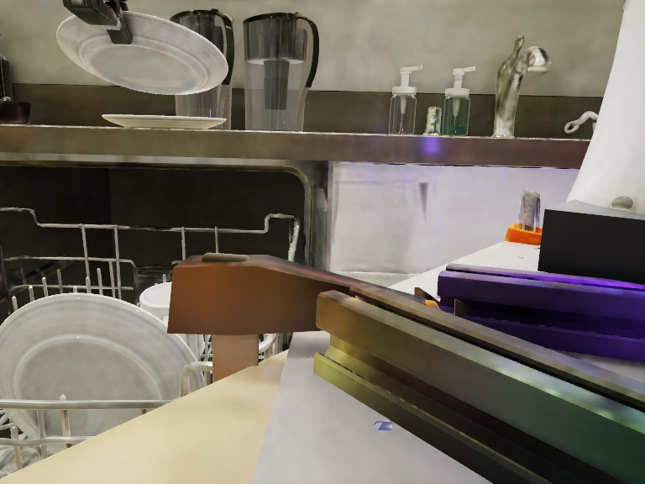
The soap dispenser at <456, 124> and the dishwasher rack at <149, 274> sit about 2.7ft from each other.
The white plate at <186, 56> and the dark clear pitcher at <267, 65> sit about 1.9ft from each other.
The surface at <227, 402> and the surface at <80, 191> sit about 3.9ft from each other.
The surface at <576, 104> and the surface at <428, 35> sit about 1.4ft from each other.
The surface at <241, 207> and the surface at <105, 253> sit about 1.3ft from each other.
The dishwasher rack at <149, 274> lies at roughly 2.9ft from the camera.
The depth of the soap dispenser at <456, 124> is 4.2ft.
